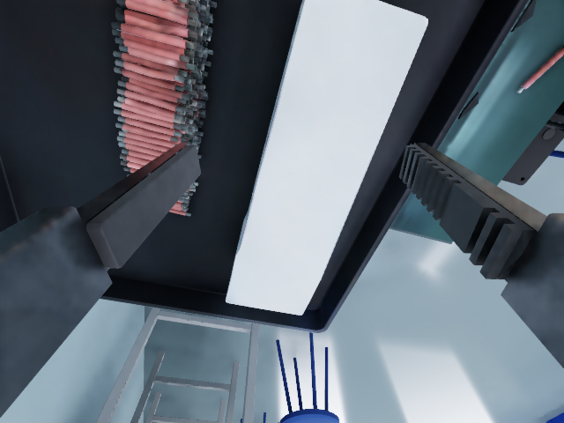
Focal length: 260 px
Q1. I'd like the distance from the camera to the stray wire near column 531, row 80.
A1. roughly 0.219 meters

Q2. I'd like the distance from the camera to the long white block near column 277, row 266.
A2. roughly 0.207 meters

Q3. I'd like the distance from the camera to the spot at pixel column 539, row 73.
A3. roughly 0.216 meters

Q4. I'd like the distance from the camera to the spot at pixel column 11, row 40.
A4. roughly 0.173 meters

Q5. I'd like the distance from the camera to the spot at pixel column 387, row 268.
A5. roughly 1.354 meters

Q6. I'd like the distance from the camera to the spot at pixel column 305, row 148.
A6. roughly 0.157 meters

